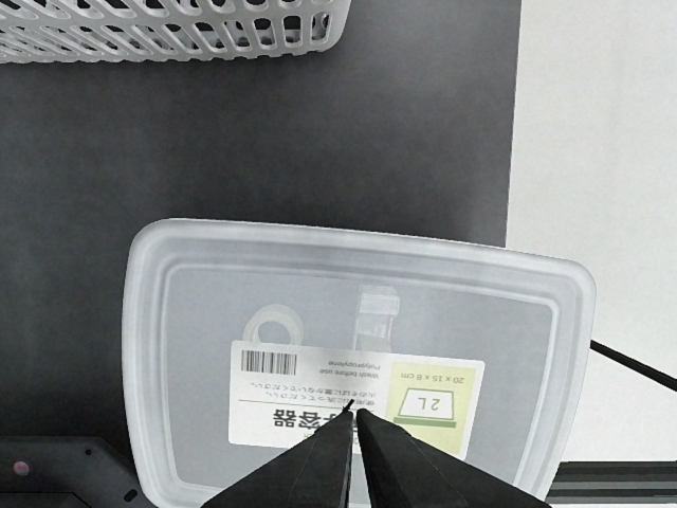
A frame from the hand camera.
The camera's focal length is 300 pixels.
how far away is the grey shopping basket near (x=276, y=34) from the camera in this shot
approx. 16.0 centimetres
Work out how far the grey shopping basket near (x=276, y=34) is from pixel (x=183, y=506).
approx. 24.9 centimetres
Tell me the distance from the viewpoint to pixel (x=151, y=123).
approx. 20.9 centimetres
Which is farther from the spot the photo was taken from, pixel (x=117, y=85) or pixel (x=183, y=506)?
pixel (x=117, y=85)
